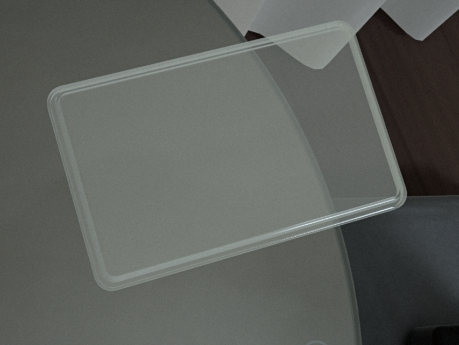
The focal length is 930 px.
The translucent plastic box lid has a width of 108 mm.
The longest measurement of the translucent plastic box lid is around 172 mm.
